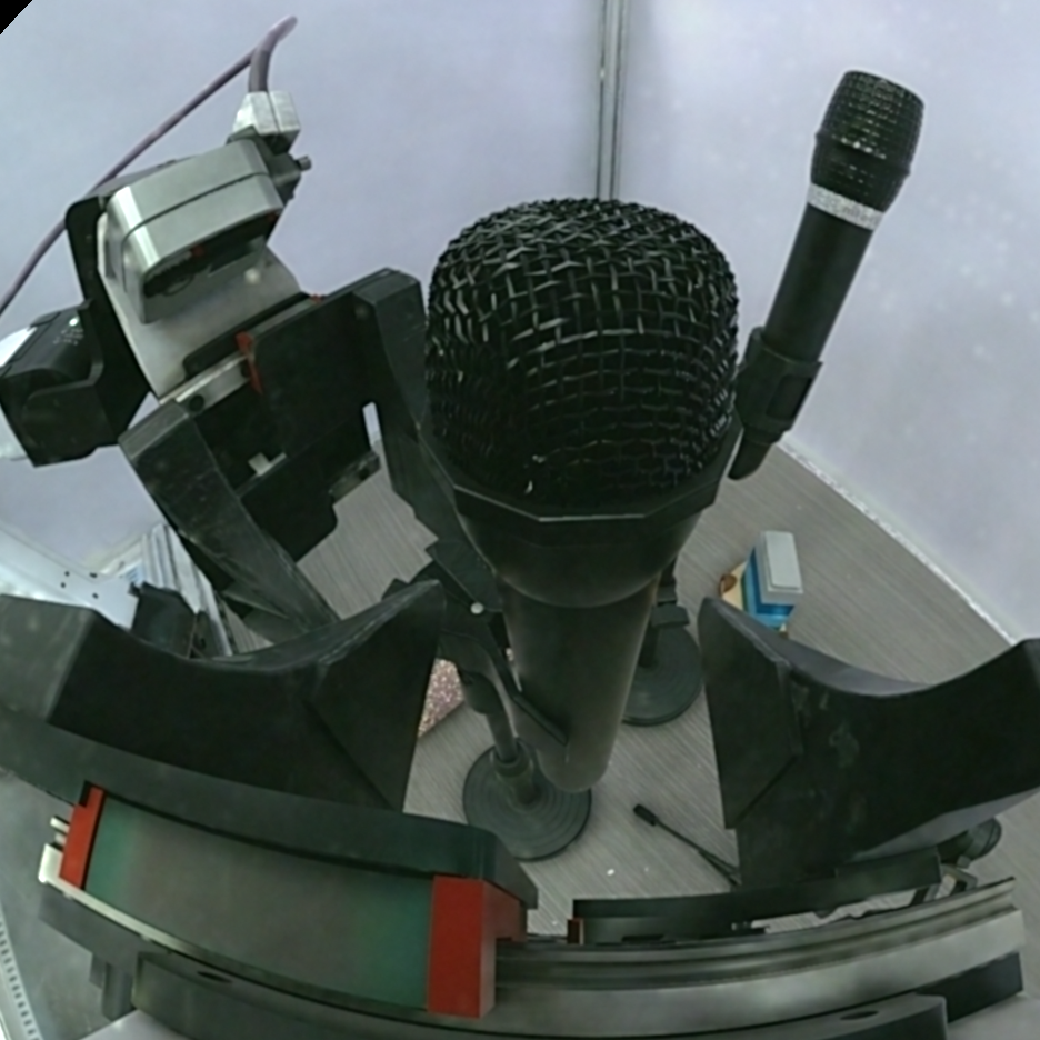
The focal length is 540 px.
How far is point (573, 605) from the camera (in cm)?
9.2
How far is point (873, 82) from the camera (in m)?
0.139
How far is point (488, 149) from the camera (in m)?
0.565
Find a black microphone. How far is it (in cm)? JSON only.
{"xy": [570, 331], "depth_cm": 5.2}
